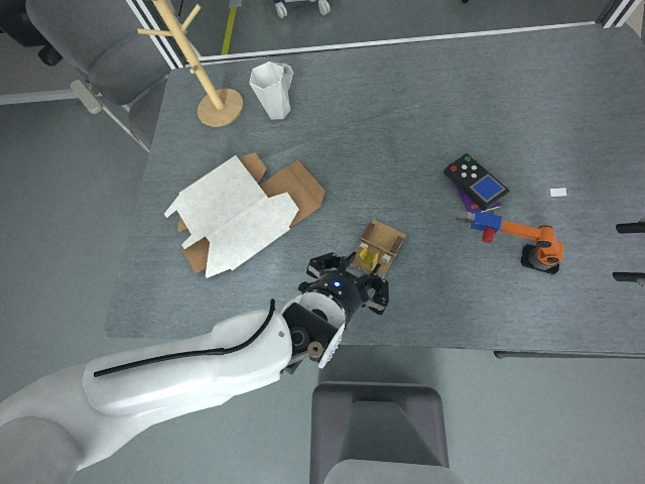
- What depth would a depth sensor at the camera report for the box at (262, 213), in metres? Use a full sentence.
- The box at (262, 213) appears at a camera distance of 0.606 metres.
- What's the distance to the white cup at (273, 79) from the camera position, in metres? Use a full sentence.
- In this image, the depth of the white cup at (273, 79) is roughly 0.696 metres.
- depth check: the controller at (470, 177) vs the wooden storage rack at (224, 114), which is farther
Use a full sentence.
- Of the controller at (470, 177) and the wooden storage rack at (224, 114), the one with the larger depth is the wooden storage rack.
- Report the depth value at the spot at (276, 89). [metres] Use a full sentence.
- The distance from the camera to the spot at (276, 89) is 0.648 metres.
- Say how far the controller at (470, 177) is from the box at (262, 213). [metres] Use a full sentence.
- Measured point to point, the controller at (470, 177) and the box at (262, 213) are 0.417 metres apart.
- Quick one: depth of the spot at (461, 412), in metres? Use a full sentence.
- Relative to the camera, the spot at (461, 412) sits at a depth of 1.229 metres.
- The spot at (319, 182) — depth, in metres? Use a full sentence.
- The z-distance from the camera to the spot at (319, 182) is 0.655 metres.
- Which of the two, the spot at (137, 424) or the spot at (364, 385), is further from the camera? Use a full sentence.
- Of the spot at (137, 424) and the spot at (364, 385), the one with the larger depth is the spot at (364, 385).
